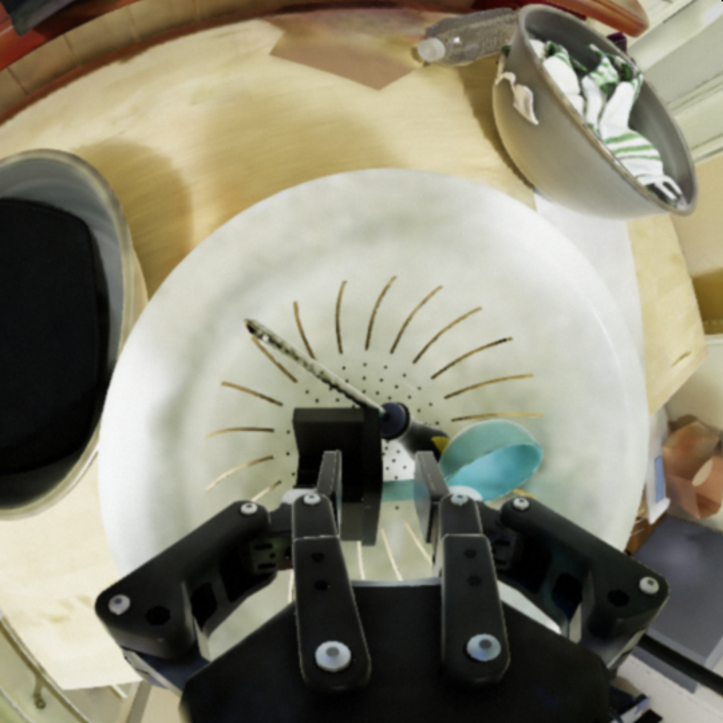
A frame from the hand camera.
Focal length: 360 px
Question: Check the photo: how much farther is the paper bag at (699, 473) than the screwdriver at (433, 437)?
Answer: 817 mm

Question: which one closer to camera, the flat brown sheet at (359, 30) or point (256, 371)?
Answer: point (256, 371)

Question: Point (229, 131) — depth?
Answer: 266 mm

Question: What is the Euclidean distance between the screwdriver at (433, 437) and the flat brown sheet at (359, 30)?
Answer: 447 mm

